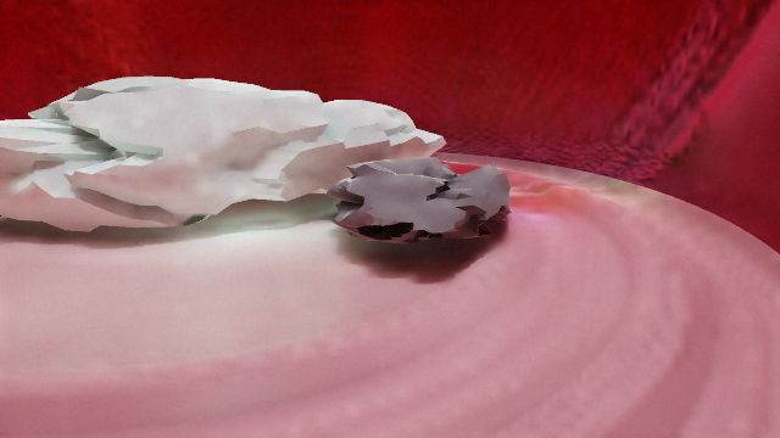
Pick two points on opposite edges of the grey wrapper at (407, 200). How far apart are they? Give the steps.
True size ≈ 3.9 cm
Edges: (336, 206), (509, 192)
Apparent size = √((509 - 336)² + (206 - 192)²) = 174 px
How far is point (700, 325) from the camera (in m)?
0.073
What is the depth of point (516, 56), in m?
0.192
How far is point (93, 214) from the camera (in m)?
0.120
